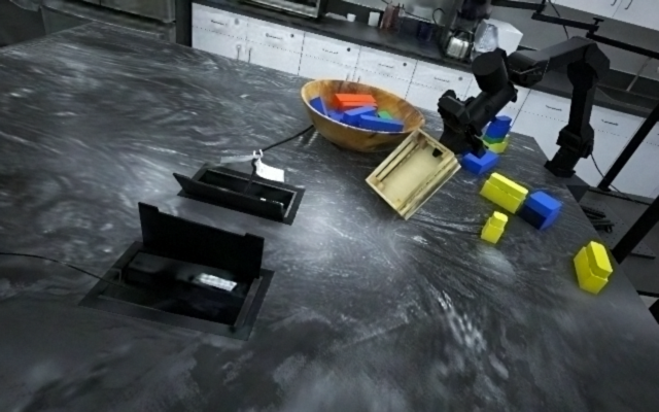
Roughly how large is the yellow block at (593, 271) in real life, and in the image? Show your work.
Actual size ≈ 9.5 cm
Edge pixels: (585, 247), (600, 289)
Size in the image = √((600 − 585)² + (289 − 247)²) = 45 px
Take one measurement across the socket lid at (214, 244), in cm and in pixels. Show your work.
Actual size ≈ 19.1 cm
Edge pixels: (141, 224), (261, 258)
Size in the image = √((261 − 141)² + (258 − 224)²) = 125 px
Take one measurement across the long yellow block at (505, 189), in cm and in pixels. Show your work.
Actual size ≈ 6.2 cm
Edge pixels: (497, 203), (511, 181)
Size in the image = √((511 − 497)² + (203 − 181)²) = 26 px
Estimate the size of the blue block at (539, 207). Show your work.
Actual size ≈ 8.3 cm
Edge pixels: (529, 224), (548, 195)
Size in the image = √((548 − 529)² + (224 − 195)²) = 35 px
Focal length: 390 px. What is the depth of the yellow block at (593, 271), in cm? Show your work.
Depth = focal length × actual size / size in the image = 390 × 9.5 / 45 = 82.3 cm
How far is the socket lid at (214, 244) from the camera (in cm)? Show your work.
Depth = focal length × actual size / size in the image = 390 × 19.1 / 125 = 59.6 cm
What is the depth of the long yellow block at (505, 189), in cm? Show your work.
Depth = focal length × actual size / size in the image = 390 × 6.2 / 26 = 93.0 cm
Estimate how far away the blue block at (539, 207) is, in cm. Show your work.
Depth = focal length × actual size / size in the image = 390 × 8.3 / 35 = 92.5 cm
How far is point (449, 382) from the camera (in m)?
0.544
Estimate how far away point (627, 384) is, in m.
0.606
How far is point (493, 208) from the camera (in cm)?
95.7
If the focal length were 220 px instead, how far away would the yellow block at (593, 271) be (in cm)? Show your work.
Depth = focal length × actual size / size in the image = 220 × 9.5 / 45 = 46.4 cm
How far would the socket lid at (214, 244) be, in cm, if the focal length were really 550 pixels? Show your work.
Depth = focal length × actual size / size in the image = 550 × 19.1 / 125 = 84.0 cm
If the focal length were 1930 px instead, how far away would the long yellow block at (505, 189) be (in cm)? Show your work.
Depth = focal length × actual size / size in the image = 1930 × 6.2 / 26 = 460.2 cm
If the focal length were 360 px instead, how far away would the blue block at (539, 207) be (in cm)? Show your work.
Depth = focal length × actual size / size in the image = 360 × 8.3 / 35 = 85.4 cm
